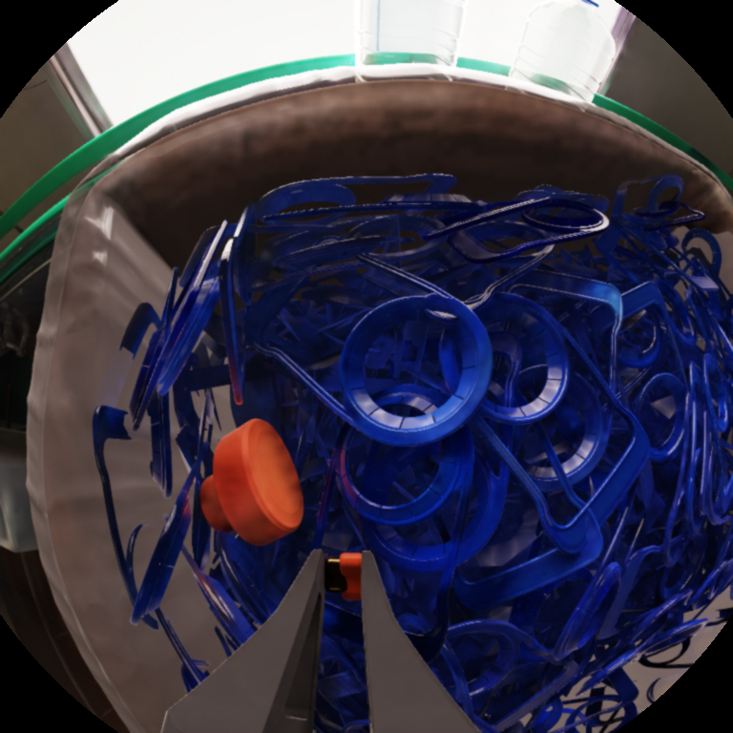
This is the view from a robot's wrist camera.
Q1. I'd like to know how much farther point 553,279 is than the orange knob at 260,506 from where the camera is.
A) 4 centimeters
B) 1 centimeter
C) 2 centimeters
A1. A

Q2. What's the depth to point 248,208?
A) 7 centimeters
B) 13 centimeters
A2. B

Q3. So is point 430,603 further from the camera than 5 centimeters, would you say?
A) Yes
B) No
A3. A

